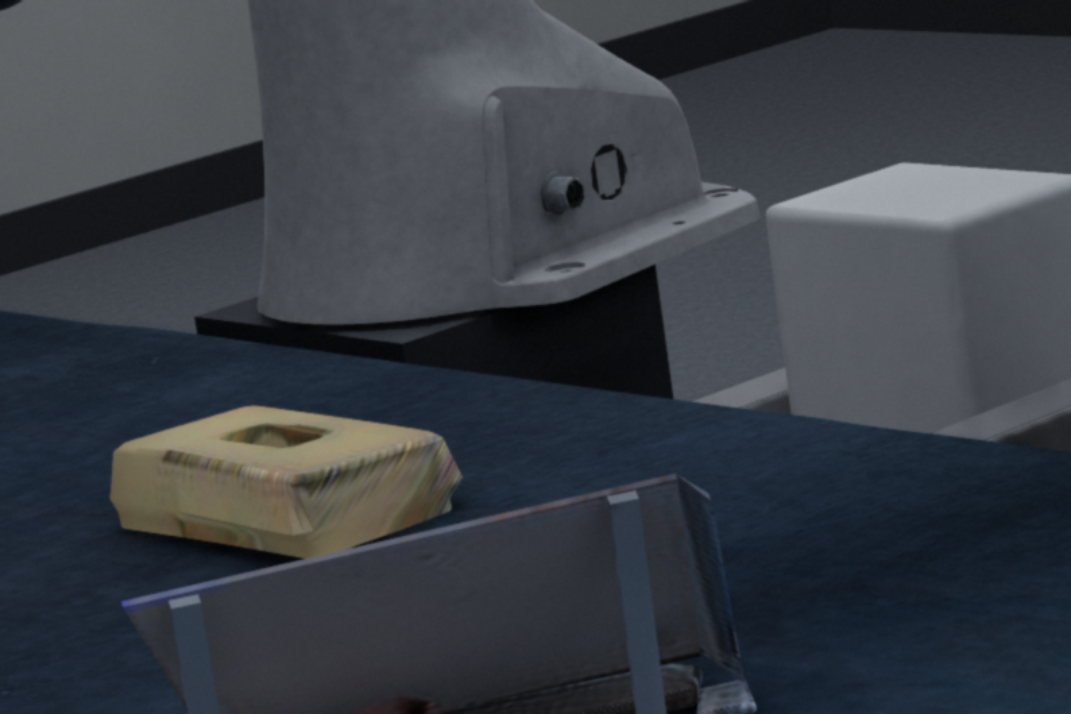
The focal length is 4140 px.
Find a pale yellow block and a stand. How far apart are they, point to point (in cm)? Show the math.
Pale yellow block: at (269, 478), depth ≈ 136.2 cm
Stand: at (528, 618), depth ≈ 113.5 cm
Gap across the image ≈ 9.5 cm
Depth gap = 136.2 - 113.5 = 22.7 cm
Total distance = √(gap across the image² + depth gap²) = √(9.5² + 22.7²) = 24.6 cm
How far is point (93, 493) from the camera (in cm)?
149.2
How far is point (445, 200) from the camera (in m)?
1.680
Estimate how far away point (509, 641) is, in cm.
114.0
